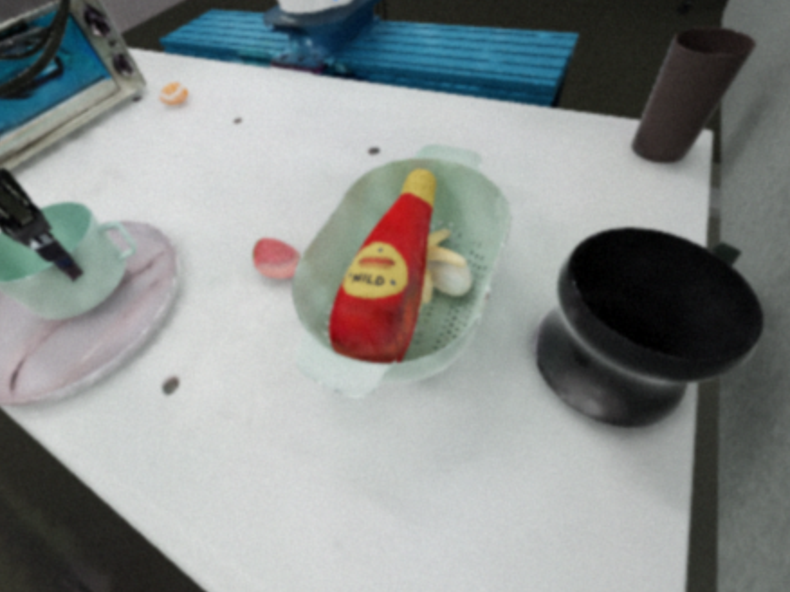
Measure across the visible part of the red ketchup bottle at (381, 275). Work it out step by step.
True span ≈ 7.0 cm
Opposite edges: (350, 267), (421, 287)
Span in pixels = √((421 − 350)² + (287 − 267)²) = 74 px
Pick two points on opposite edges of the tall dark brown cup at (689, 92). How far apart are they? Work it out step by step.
True span ≈ 7.8 cm
Opposite edges: (659, 74), (715, 109)
Span in pixels = √((715 − 659)² + (109 − 74)²) = 66 px
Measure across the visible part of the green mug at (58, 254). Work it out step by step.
True span ≈ 13.1 cm
Opposite edges: (24, 306), (89, 208)
Span in pixels = √((89 − 24)² + (306 − 208)²) = 118 px
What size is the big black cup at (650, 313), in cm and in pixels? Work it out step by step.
True span ≈ 16.4 cm
Opposite edges: (630, 427), (665, 233)
Span in pixels = √((665 − 630)² + (427 − 233)²) = 197 px
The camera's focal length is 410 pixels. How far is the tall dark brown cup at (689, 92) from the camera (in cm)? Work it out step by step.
Depth = focal length × true span / span in pixels = 410 × 7.8 / 66 = 48.5 cm
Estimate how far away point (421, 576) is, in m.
0.304
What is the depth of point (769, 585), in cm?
23.5
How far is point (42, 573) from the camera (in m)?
0.836
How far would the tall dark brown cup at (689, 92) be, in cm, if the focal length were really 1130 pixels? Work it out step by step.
Depth = focal length × true span / span in pixels = 1130 × 7.8 / 66 = 133.5 cm
